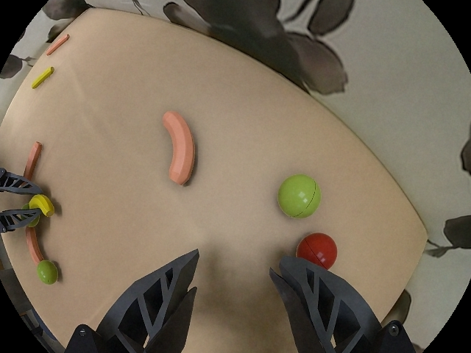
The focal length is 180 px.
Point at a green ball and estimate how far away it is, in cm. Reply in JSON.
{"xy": [293, 195], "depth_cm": 11.5}
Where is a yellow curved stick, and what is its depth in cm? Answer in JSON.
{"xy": [43, 204], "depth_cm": 11.7}
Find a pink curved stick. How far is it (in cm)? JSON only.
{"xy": [182, 176], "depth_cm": 13.3}
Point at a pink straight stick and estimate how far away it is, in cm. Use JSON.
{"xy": [36, 151], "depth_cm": 14.1}
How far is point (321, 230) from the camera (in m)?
0.14
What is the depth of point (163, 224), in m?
0.14
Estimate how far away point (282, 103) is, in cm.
15.9
